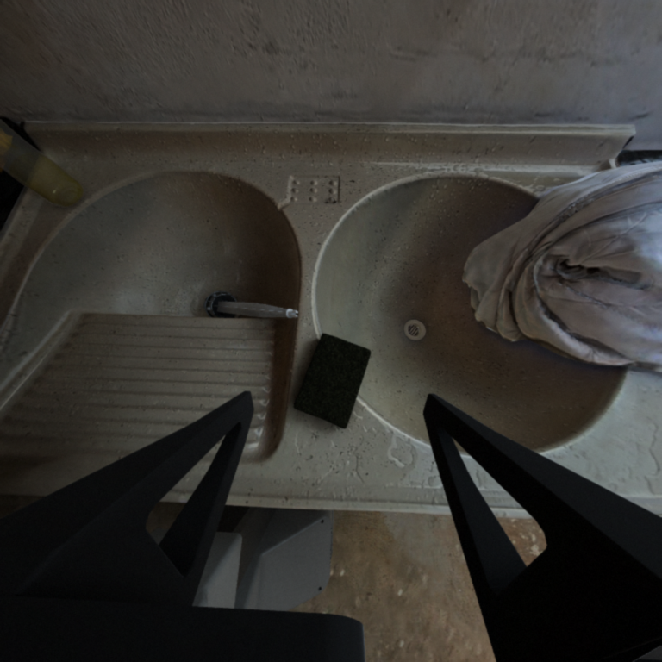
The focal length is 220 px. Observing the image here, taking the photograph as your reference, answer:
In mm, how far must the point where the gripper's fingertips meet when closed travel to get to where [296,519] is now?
875

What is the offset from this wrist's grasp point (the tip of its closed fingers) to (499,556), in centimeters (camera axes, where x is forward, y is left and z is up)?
(-4.1, -5.2, -3.7)

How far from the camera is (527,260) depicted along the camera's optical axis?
0.326m

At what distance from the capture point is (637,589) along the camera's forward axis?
0.034 m

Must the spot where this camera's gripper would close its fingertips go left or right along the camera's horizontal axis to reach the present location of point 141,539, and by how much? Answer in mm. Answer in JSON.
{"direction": "left", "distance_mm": 49}

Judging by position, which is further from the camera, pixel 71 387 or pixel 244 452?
pixel 71 387

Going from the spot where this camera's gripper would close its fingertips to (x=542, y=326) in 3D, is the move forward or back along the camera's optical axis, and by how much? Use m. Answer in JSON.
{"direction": "forward", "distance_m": 0.216}

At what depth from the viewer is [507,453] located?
60mm

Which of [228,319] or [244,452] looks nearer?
[244,452]

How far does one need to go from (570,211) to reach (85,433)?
0.741 m

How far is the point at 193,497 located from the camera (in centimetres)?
8.3

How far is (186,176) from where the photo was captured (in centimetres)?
42.8

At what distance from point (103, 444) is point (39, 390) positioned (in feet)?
0.534

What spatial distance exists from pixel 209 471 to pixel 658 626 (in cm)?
11.5

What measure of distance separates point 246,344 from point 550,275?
473 millimetres

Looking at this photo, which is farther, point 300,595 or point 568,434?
point 300,595

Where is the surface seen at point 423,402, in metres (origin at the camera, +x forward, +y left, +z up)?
(0.443, -0.190, -0.146)

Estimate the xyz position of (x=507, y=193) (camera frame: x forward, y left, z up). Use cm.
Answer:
(40.8, -33.4, 26.0)

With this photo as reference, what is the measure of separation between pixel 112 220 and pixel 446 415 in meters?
0.661

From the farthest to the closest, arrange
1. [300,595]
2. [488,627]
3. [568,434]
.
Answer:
1. [300,595]
2. [568,434]
3. [488,627]

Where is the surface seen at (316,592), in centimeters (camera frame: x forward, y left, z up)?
(68.4, 4.5, -83.0)

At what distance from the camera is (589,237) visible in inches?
10.13

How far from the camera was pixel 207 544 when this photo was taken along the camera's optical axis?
3.09 inches

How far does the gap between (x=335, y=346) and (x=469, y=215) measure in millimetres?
431

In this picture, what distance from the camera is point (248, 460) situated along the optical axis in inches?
11.42

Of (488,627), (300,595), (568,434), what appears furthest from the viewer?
(300,595)

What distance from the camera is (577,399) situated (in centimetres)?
33.3
